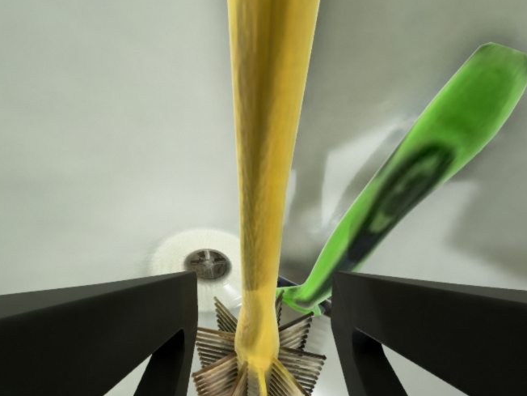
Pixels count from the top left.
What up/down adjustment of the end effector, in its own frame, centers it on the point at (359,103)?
4.7 centimeters up in the wrist view.
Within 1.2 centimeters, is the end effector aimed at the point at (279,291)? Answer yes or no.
no
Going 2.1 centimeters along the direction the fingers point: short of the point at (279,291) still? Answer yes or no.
yes
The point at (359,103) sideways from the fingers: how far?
Best guess: 2.5 centimeters right.
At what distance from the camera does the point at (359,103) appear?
Maybe 7.8 centimeters.
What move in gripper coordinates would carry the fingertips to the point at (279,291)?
Shift 0.8 centimeters right, 2.1 centimeters down and 4.4 centimeters forward.
